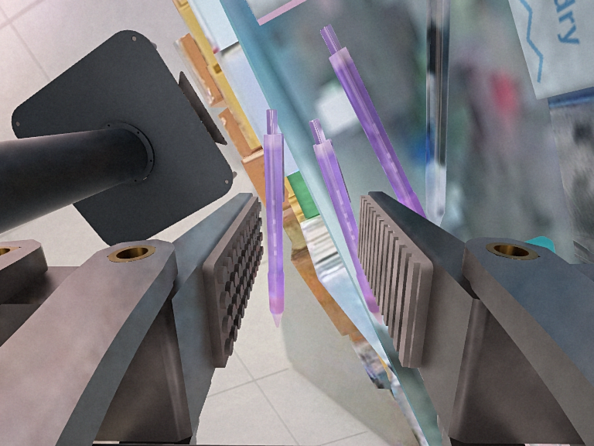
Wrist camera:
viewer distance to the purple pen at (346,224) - 0.186 meters
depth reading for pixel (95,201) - 1.020 meters
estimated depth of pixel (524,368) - 0.041 meters
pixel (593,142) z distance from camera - 0.149 meters
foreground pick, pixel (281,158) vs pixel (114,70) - pixel (281,158)
